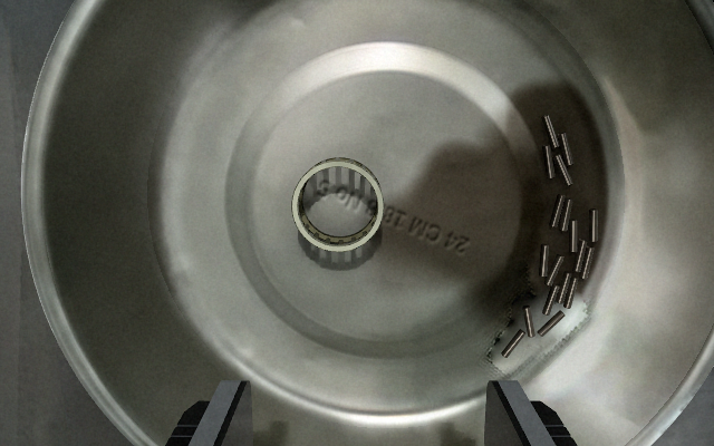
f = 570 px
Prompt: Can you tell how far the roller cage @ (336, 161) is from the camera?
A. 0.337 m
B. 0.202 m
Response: B.

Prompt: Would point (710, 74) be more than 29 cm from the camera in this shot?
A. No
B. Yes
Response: A.

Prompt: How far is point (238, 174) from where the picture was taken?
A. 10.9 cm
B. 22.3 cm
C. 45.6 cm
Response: B.

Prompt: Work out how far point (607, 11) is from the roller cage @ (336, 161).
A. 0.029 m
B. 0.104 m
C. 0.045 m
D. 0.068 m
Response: B.

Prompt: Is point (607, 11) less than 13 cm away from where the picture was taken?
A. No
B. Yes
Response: A.

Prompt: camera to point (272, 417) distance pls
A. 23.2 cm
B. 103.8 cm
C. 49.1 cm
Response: A.

